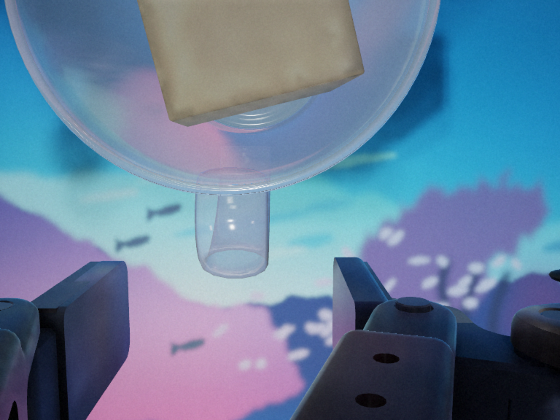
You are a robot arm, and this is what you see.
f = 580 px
1. Say the depth of the surface at <132, 362>. No need to be exact.
27cm.
2. How far from the camera would you say the surface at <464, 66> is? No need to be exact.
25cm.
3. The surface at <154, 364> from the surface at <464, 66>, distance? No need to be exact.
19cm.
4. how far away is the surface at <490, 307> from the camera in this shot
No need to be exact.
26cm.
5. So how far away from us is the surface at <531, 130> in this picture? No need to be exact.
25cm.
6. Is the camera more than 40cm away from the surface at <262, 343>? (yes/no)
No.
